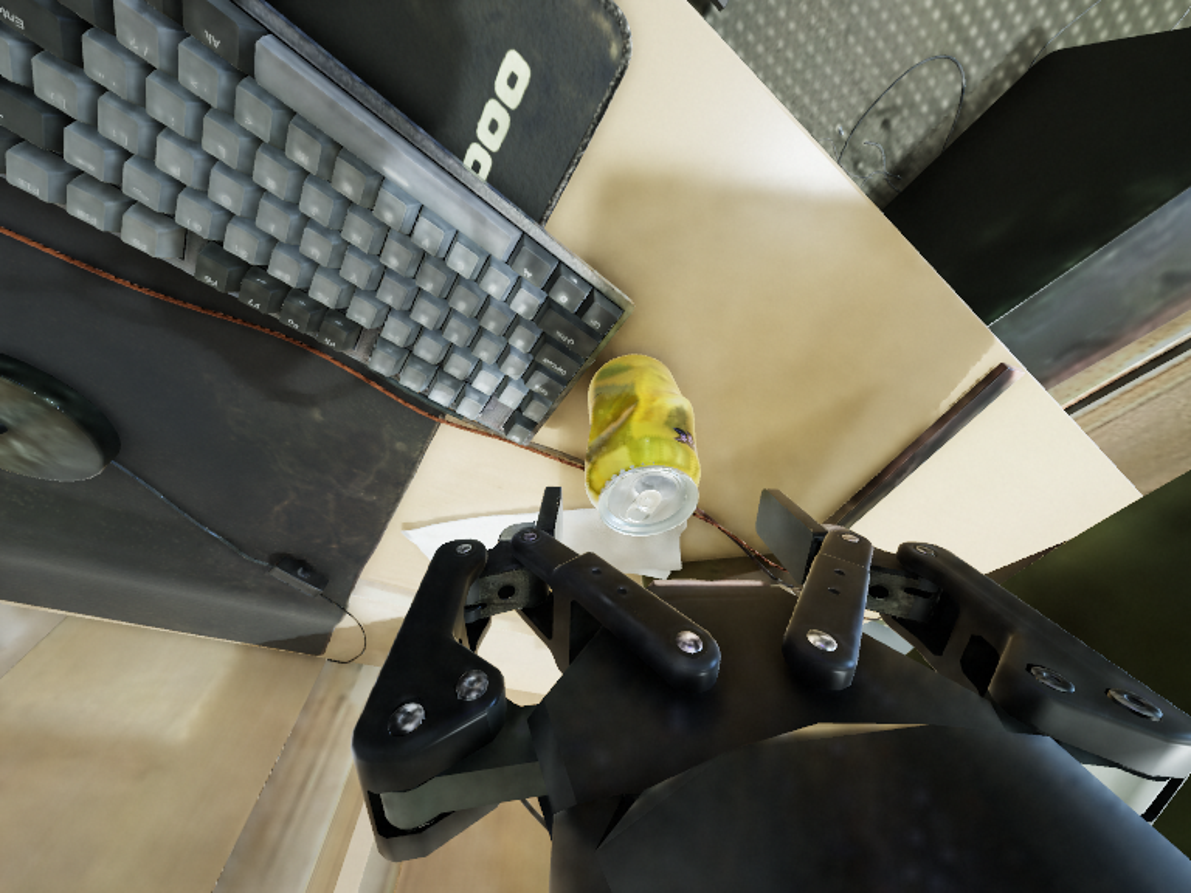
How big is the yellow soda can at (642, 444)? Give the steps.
Actual size ≈ 12.0 cm
Edges: (642, 355), (642, 536)
Size in the image = 536 − 355 = 181 px
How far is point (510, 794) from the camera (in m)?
0.06
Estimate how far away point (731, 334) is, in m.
0.26
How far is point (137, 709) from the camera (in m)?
0.45
